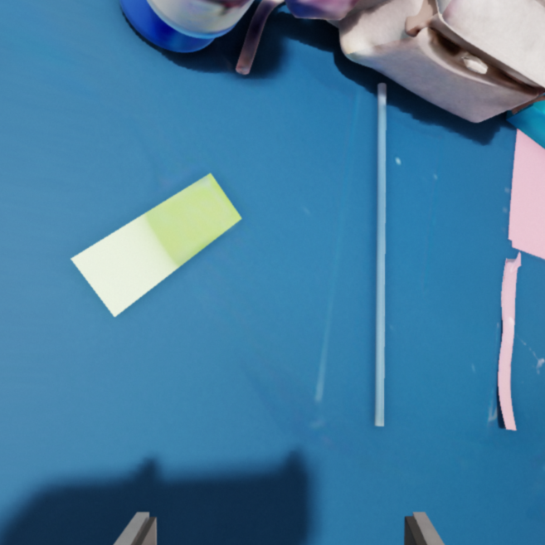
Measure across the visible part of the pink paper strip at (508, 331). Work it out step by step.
True size: about 15.5 cm
Endpoints: (506, 428), (511, 258)
Apparent size = sqrt((511 - 506)^2 + (428 - 258)^2) = 170 px
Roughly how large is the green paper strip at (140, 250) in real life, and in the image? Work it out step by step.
True size: about 10.6 cm
Endpoints: (92, 287), (222, 190)
Apparent size = sqrt((222 - 92)^2 + (287 - 190)^2) = 162 px
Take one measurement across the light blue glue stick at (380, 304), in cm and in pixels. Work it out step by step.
True size: about 27.5 cm
Endpoints: (379, 426), (382, 82)
Apparent size = sqrt((382 - 379)^2 + (426 - 82)^2) = 344 px
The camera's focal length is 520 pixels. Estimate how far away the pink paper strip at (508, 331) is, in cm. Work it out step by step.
Distance = focal length * true size / apparent size = 520 * 15.5 / 170 = 47.4 cm
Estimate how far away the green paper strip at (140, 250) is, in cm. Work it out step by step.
Distance = focal length * true size / apparent size = 520 * 10.6 / 162 = 34.0 cm
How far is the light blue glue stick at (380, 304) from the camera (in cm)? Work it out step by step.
Distance = focal length * true size / apparent size = 520 * 27.5 / 344 = 41.6 cm
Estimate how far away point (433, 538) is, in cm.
15.6
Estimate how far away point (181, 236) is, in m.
0.34
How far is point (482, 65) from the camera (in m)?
0.36
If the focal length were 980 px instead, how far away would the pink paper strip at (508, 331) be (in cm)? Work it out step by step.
Distance = focal length * true size / apparent size = 980 * 15.5 / 170 = 89.4 cm
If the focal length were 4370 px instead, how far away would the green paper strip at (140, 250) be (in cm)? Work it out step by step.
Distance = focal length * true size / apparent size = 4370 * 10.6 / 162 = 285.9 cm
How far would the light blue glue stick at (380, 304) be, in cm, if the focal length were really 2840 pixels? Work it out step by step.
Distance = focal length * true size / apparent size = 2840 * 27.5 / 344 = 227.0 cm
